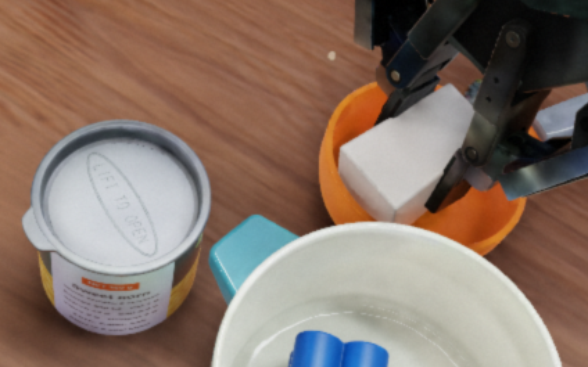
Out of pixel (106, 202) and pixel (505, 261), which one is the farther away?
pixel (505, 261)
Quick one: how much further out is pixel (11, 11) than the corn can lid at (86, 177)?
98 millimetres
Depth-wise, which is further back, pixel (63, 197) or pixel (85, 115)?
pixel (85, 115)
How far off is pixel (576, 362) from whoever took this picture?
459 millimetres
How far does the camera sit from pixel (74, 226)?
400 millimetres
